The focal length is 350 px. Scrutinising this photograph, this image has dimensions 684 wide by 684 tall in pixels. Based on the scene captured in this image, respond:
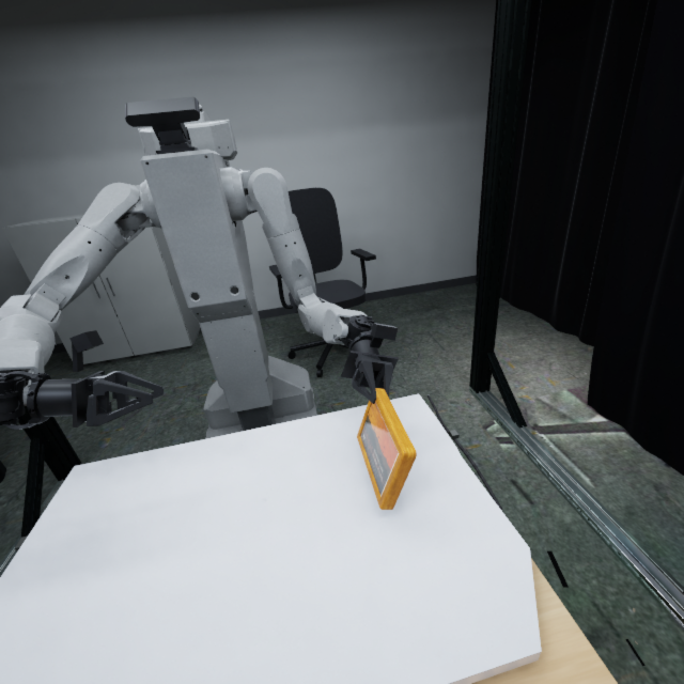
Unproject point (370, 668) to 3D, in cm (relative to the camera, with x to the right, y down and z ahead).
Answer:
(3.2, 37.4, 40.1)

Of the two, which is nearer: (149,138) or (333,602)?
(333,602)

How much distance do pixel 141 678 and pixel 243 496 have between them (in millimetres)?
256

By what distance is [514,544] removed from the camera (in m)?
0.508

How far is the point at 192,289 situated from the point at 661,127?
1657mm

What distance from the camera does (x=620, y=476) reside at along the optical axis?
4.679 ft

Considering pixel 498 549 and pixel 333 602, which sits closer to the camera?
pixel 333 602

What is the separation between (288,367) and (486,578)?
1312 millimetres

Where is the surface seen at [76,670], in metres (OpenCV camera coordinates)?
(-0.325, 0.402, 0.429)

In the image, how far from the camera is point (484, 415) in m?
1.831

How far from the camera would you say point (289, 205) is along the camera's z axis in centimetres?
109.3

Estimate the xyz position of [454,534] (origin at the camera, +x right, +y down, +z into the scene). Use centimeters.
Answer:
(17.1, 29.2, 53.0)

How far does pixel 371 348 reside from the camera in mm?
714

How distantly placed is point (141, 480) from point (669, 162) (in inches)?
72.73

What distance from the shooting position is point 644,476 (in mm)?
1414

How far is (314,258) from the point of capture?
2467 millimetres

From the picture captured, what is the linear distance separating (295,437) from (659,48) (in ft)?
5.505

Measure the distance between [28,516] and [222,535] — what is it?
146.6 centimetres

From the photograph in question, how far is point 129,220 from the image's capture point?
104.1 cm

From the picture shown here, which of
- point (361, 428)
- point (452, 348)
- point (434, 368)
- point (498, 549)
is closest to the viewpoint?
point (498, 549)

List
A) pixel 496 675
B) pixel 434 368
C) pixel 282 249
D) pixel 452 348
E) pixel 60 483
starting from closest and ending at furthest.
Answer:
pixel 496 675 < pixel 282 249 < pixel 60 483 < pixel 434 368 < pixel 452 348

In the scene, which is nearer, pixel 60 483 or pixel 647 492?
pixel 647 492

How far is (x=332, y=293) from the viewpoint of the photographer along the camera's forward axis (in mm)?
2333
